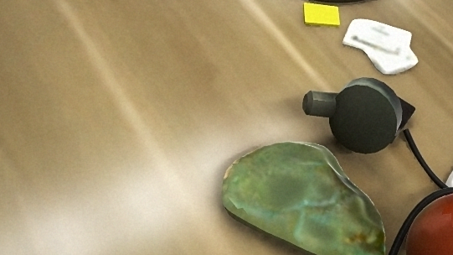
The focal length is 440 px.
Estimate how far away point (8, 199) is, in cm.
28.1
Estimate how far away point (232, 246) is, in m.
0.295
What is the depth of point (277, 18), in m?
0.438
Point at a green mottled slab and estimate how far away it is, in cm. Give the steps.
Position in the image: (275, 189)
Endpoints: (233, 161), (385, 233)
Span in pixels = sqrt((385 - 233)^2 + (233 - 161)^2) = 168 px
Actual span: about 11.3 cm
Depth = focal length * actual span / span in pixels = 440 * 11.3 / 168 = 29.6 cm
